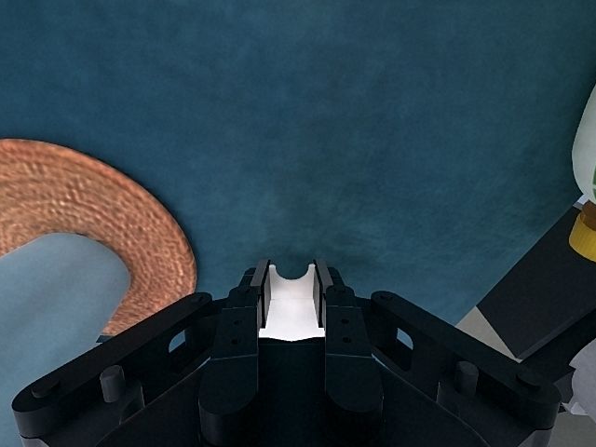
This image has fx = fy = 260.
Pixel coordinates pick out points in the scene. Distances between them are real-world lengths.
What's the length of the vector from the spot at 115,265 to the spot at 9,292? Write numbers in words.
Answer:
Fifty-one millimetres
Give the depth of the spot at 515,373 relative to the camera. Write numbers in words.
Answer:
Sixty-eight millimetres
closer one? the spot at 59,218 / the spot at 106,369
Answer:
The spot at 106,369
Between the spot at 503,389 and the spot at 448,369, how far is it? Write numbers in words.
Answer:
Fifteen millimetres
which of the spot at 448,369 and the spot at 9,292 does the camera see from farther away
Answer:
The spot at 9,292
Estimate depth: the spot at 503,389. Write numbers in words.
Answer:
Sixty-five millimetres
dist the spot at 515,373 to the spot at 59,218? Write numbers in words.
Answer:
Two hundred twenty-three millimetres
